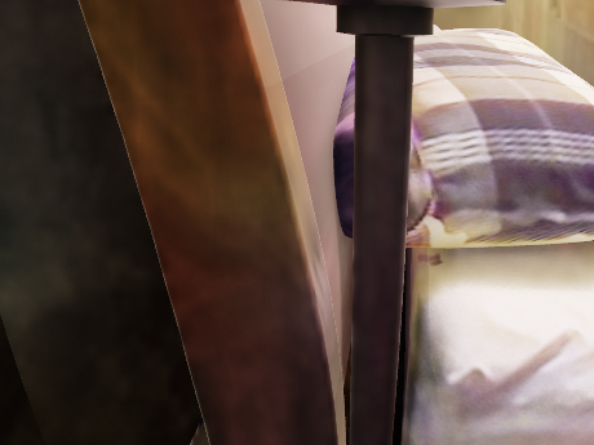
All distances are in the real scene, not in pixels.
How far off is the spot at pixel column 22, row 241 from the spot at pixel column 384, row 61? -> 55.5 cm
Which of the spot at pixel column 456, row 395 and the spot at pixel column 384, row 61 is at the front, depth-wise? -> The spot at pixel column 384, row 61
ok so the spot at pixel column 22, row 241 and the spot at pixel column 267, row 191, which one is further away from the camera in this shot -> The spot at pixel column 22, row 241
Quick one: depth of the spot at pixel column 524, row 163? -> 51.0 cm
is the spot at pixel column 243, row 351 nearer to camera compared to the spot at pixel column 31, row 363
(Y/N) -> Y
